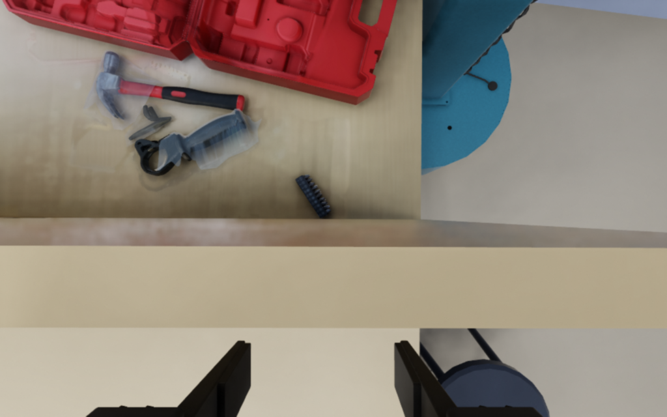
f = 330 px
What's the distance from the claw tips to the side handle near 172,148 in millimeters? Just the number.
436
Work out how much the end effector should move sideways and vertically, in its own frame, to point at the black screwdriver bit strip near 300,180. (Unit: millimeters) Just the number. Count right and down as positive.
-46, -125
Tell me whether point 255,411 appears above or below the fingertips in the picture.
below
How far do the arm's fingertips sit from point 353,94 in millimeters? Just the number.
397
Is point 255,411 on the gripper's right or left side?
left
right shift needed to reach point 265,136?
no
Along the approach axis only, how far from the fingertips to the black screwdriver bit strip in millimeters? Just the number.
347
